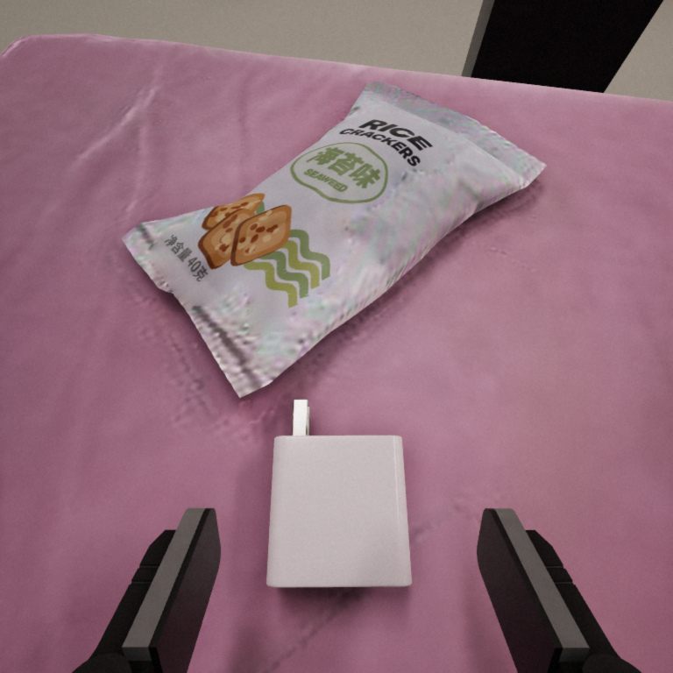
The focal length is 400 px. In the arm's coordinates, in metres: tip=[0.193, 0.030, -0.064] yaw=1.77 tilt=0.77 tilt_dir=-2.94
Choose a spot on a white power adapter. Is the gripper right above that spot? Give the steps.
White power adapter: pixel (324, 487)
Where the gripper would land: (346, 521)
Error right in the image: about -0.008 m
Error up in the image: about 0.012 m
Image right, in the arm's axes = (cos(yaw), sin(yaw)) = (cos(1.77), sin(1.77)) = (-0.198, 0.980)
Image up, in the arm's axes = (-sin(yaw), cos(yaw)) = (-0.980, -0.198)
Move = error right * image right + error up * image up = -0.008 * (-0.198, 0.980) + 0.012 * (-0.980, -0.198) = (-0.010, -0.010) m
New position = tip + move = (0.193, 0.030) + (-0.010, -0.010) = (0.183, 0.020) m
Distance to move = sqrt((-0.010)^2 + (-0.010)^2) = 0.014 m
Lined up (within 0.02 m)? 0.014 < 0.02, so yes
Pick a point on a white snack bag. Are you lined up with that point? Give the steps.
White snack bag: pixel (361, 181)
Where the gripper would land: (346, 521)
Error right in the image: about 0.008 m
Error up in the image: about 0.145 m
Image right, in the arm's axes = (cos(yaw), sin(yaw)) = (cos(1.77), sin(1.77)) = (-0.198, 0.980)
Image up, in the arm's axes = (-sin(yaw), cos(yaw)) = (-0.980, -0.198)
Move = error right * image right + error up * image up = 0.008 * (-0.198, 0.980) + 0.145 * (-0.980, -0.198) = (-0.144, -0.021) m
New position = tip + move = (0.193, 0.030) + (-0.144, -0.021) = (0.049, 0.009) m
Distance to move = sqrt((-0.144)^2 + (-0.021)^2) = 0.146 m
Lined up (within 0.02 m)? 0.146 >= 0.02, so no
